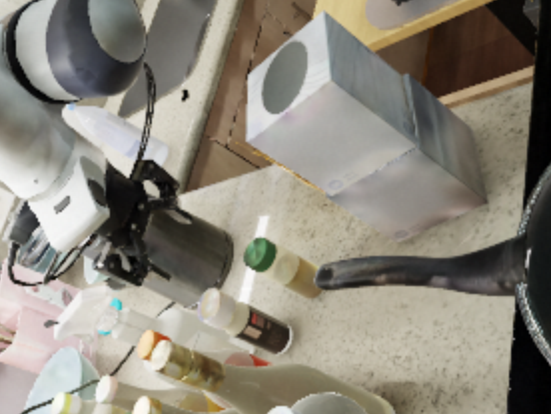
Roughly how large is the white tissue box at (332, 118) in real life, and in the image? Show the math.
Real span ≈ 16.3 cm
Endpoints: (275, 51), (376, 169)
Span in pixels = √((376 − 275)² + (169 − 51)²) = 155 px
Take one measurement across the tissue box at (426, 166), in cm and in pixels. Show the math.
Real span ≈ 15.8 cm
Endpoints: (382, 233), (459, 118)
Span in pixels = √((459 − 382)² + (233 − 118)²) = 138 px
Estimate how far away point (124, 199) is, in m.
0.66
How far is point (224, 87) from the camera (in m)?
1.47
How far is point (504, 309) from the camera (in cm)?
61.1
